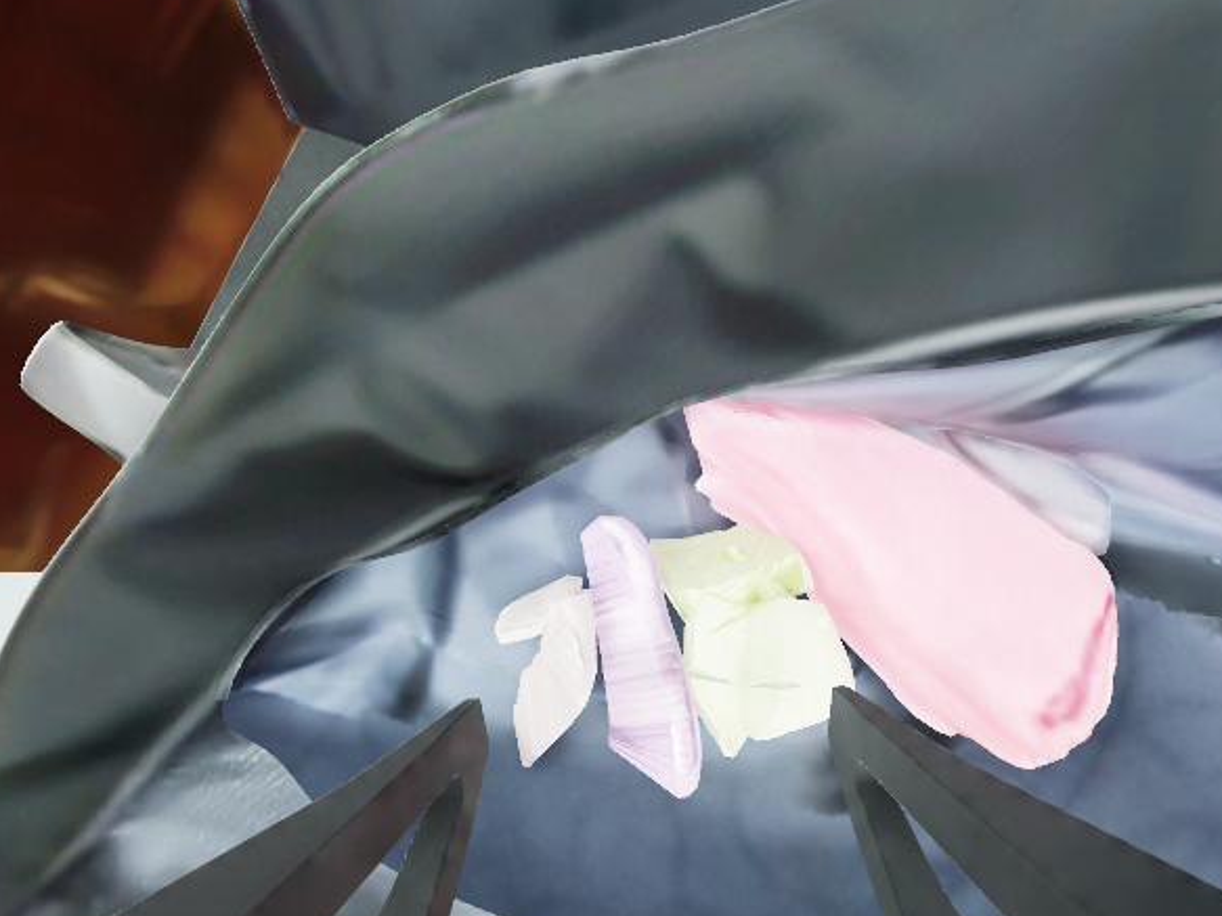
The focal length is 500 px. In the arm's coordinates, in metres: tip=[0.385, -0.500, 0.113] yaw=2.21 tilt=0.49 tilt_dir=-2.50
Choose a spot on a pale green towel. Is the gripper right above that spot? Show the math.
Pale green towel: at (747, 686)
Going straight down, the gripper lands at: (658, 640)
Gap right in the picture: about 0.038 m
Gap up in the picture: about -0.021 m
Picture right, in the arm's axes = (cos(yaw), sin(yaw)) = (cos(2.21), sin(2.21)) = (-0.597, 0.803)
Picture up, in the arm's axes = (-sin(yaw), cos(yaw)) = (-0.803, -0.597)
Move = gap right * picture right + gap up * picture up = 0.038 * (-0.597, 0.803) + (-0.021) * (-0.803, -0.597) = (-0.006, 0.043) m
Goal = tip + move = (0.385, -0.500) + (-0.006, 0.043) = (0.379, -0.457) m
Length of the move = sqrt((-0.006)^2 + 0.043^2) = 0.043 m
Lined up (within 0.02 m)? 0.043 >= 0.02, so no
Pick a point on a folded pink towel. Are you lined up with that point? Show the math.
Folded pink towel: at (982, 665)
Going straight down, the gripper lands at: (658, 640)
Gap right in the picture: about 0.130 m
Gap up in the picture: about -0.013 m
Picture right, in the arm's axes = (cos(yaw), sin(yaw)) = (cos(2.21), sin(2.21)) = (-0.597, 0.803)
Picture up, in the arm's axes = (-sin(yaw), cos(yaw)) = (-0.803, -0.597)
Move = gap right * picture right + gap up * picture up = 0.130 * (-0.597, 0.803) + (-0.013) * (-0.803, -0.597) = (-0.067, 0.112) m
Goal = tip + move = (0.385, -0.500) + (-0.067, 0.112) = (0.318, -0.388) m
Length of the move = sqrt((-0.067)^2 + 0.112^2) = 0.131 m
Lined up (within 0.02 m)? 0.131 >= 0.02, so no
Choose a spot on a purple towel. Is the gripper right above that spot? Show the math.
Purple towel: at (657, 669)
Going straight down, the gripper lands at: (658, 640)
Gap right in the picture: about -0.001 m
Gap up in the picture: about -0.012 m
Picture right, in the arm's axes = (cos(yaw), sin(yaw)) = (cos(2.21), sin(2.21)) = (-0.597, 0.803)
Picture up, in the arm's axes = (-sin(yaw), cos(yaw)) = (-0.803, -0.597)
Move = gap right * picture right + gap up * picture up = -0.001 * (-0.597, 0.803) + (-0.012) * (-0.803, -0.597) = (0.010, 0.006) m
Goal = tip + move = (0.385, -0.500) + (0.010, 0.006) = (0.395, -0.494) m
Length of the move = sqrt(0.010^2 + 0.006^2) = 0.012 m
Lined up (within 0.02 m)? 0.012 < 0.02, so yes
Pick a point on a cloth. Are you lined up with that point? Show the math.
Cloth: at (1070, 506)
Going straight down, the gripper lands at: (658, 640)
Gap right in the picture: about 0.180 m
Gap up in the picture: about 0.051 m
Picture right, in the arm's axes = (cos(yaw), sin(yaw)) = (cos(2.21), sin(2.21)) = (-0.597, 0.803)
Picture up, in the arm's axes = (-sin(yaw), cos(yaw)) = (-0.803, -0.597)
Move = gap right * picture right + gap up * picture up = 0.180 * (-0.597, 0.803) + 0.051 * (-0.803, -0.597) = (-0.148, 0.114) m
Goal = tip + move = (0.385, -0.500) + (-0.148, 0.114) = (0.237, -0.386) m
Length of the move = sqrt((-0.148)^2 + 0.114^2) = 0.187 m
Lined up (within 0.02 m)? 0.187 >= 0.02, so no
